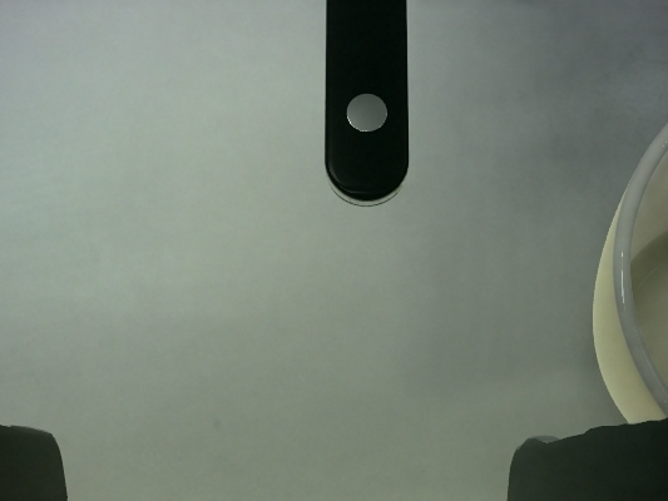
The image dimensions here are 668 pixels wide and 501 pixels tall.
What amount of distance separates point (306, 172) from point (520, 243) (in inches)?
2.69

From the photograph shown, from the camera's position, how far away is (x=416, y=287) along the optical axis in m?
0.256

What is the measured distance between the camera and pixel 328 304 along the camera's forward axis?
260 millimetres

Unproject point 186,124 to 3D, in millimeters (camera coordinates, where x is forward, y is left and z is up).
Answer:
(282, 48, 41)

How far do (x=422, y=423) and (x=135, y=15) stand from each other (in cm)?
16.4

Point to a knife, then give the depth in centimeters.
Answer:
(367, 103), 13.8 centimeters

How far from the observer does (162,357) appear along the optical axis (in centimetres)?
26.6

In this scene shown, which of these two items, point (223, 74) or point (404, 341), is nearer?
point (404, 341)

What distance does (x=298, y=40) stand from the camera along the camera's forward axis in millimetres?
281

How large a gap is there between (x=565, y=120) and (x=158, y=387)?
145mm

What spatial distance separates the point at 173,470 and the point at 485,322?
0.332 feet

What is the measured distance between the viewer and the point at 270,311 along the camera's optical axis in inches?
10.35

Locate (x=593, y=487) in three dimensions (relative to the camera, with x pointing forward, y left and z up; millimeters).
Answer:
(84, -25, -23)

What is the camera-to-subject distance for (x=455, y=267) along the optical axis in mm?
255

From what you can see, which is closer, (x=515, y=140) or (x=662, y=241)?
(x=662, y=241)

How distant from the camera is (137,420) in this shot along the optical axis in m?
0.263

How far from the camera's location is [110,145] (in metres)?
0.285

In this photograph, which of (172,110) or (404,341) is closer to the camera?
(404,341)
